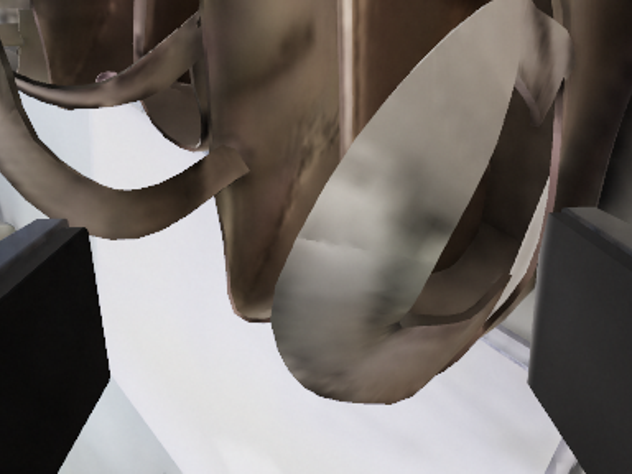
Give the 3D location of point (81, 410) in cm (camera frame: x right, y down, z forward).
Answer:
(-2.8, 2.1, 6.7)

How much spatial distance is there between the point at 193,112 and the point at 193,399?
2.061ft

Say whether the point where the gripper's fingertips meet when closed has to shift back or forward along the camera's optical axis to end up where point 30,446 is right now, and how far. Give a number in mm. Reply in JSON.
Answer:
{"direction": "back", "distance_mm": 20}

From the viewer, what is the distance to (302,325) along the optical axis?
0.269ft

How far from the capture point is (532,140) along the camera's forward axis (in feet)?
1.343

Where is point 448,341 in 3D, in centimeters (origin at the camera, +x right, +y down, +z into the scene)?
(3.5, 2.8, 15.2)

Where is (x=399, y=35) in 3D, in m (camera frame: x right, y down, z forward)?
(0.040, -0.098, 0.278)

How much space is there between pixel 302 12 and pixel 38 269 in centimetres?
29.0

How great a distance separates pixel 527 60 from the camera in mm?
150

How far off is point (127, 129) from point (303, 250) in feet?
2.831

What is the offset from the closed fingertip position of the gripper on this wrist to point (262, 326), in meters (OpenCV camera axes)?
(-0.066, 0.103, 0.625)

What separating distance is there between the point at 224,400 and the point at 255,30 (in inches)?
24.87

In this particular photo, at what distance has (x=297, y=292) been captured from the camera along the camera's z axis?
77 millimetres

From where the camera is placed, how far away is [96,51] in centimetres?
43.0

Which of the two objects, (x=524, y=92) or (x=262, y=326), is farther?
(x=262, y=326)

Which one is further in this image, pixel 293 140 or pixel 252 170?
pixel 293 140

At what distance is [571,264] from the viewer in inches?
2.53

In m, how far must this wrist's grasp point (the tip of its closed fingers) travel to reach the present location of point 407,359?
0.067

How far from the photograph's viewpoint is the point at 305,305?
78mm

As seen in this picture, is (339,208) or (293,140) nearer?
(339,208)

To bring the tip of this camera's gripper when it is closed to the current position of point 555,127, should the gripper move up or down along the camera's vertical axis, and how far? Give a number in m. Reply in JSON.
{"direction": "up", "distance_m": 0.043}

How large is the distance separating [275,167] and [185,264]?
20.83 inches

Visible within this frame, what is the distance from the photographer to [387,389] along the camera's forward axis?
13.8 centimetres

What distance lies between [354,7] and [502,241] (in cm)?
25.0

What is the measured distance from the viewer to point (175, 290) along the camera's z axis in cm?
86.3

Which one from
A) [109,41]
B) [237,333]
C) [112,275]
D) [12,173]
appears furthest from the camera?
[112,275]

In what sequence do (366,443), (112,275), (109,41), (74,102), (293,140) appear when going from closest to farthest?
(74,102) < (293,140) < (109,41) < (366,443) < (112,275)
